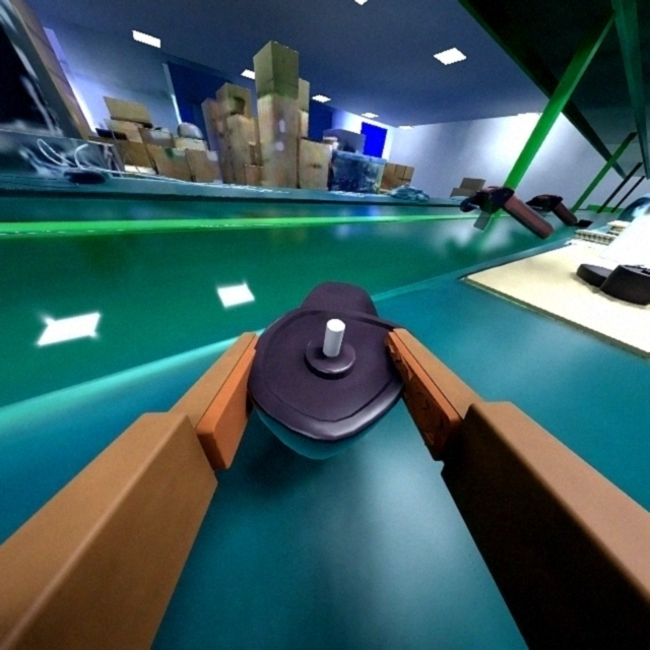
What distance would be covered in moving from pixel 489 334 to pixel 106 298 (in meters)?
0.313

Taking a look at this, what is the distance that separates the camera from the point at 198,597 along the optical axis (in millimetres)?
48

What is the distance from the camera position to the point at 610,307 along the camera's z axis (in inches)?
7.89

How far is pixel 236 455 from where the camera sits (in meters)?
0.072

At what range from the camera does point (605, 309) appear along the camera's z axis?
0.195 metres

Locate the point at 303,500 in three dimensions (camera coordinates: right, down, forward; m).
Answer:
(-0.007, 0.059, 0.064)

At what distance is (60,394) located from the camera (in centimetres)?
8.4

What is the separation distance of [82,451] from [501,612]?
13.9 cm

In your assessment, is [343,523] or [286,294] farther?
[286,294]

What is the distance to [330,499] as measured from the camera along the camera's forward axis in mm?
65

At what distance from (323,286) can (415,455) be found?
0.307ft

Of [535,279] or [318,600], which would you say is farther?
[535,279]

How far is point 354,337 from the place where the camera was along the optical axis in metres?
0.065

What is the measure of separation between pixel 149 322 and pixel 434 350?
20.5 centimetres

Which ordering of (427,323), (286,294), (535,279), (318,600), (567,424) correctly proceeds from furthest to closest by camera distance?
(535,279) > (286,294) > (427,323) > (567,424) > (318,600)

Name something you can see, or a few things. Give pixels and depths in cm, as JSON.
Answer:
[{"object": "tan cardboard sheet", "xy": [533, 276], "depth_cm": 25.4}]

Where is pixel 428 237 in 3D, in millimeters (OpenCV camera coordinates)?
(250, -213, 462)

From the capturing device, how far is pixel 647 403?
110 millimetres
